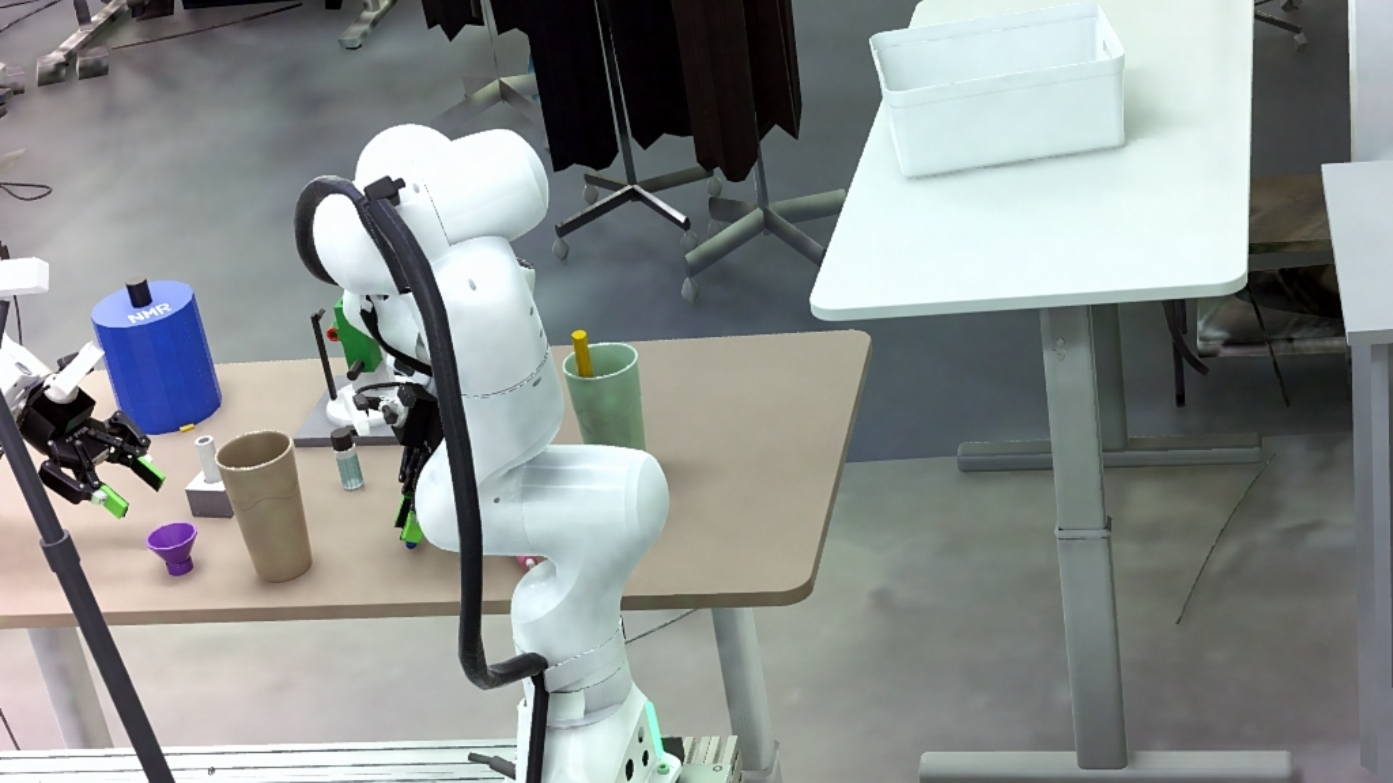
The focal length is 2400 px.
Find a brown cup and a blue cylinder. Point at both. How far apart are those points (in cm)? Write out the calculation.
Brown cup: pixel (267, 475), depth ≈ 269.5 cm
Blue cylinder: pixel (139, 335), depth ≈ 308.1 cm
Offset in the image plane ≈ 28.7 cm
Depth offset = 308.1 − 269.5 = 38.6 cm
Total distance = √(offset in the image plane² + depth offset²) = √(28.7² + 38.6²) = 48.1 cm
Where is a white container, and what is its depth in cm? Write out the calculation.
Pixel: (1020, 102)
Edges: (884, 107), (1123, 70)
Size in the image = √((1123 − 884)² + (107 − 70)²) = 242 px
Actual size ≈ 34.6 cm
Distance = focal length × actual size ÷ size in the image = 2400 × 34.6 ÷ 242 = 343.1 cm
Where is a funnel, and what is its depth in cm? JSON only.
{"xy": [182, 534], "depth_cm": 283.1}
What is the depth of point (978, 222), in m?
3.351
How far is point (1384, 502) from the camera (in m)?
3.156
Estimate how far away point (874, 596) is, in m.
4.182
